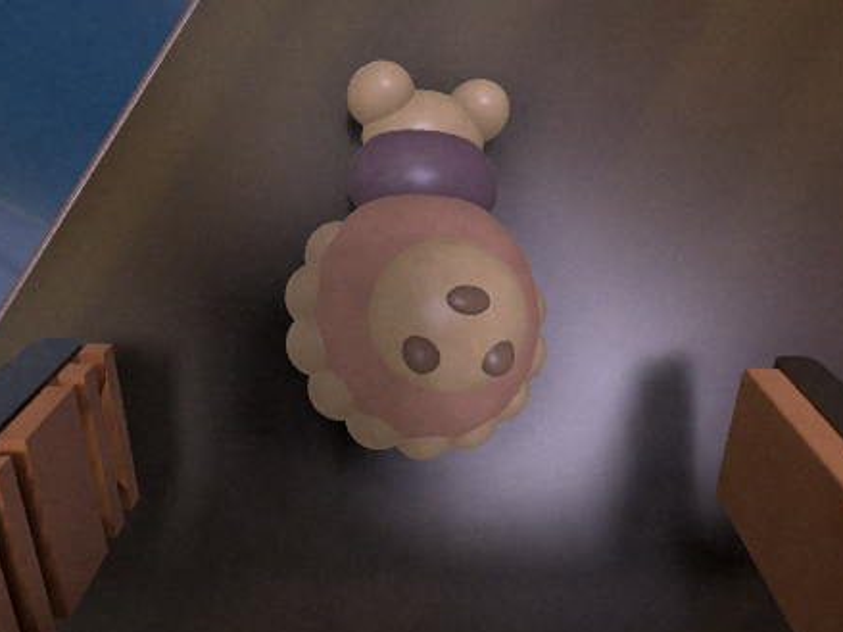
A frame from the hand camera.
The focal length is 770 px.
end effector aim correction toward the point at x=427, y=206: left by 0.0 cm; up by 1.7 cm
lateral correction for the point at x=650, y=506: right
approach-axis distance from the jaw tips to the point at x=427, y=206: 1.5 cm
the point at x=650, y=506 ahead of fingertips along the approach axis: 1.5 cm
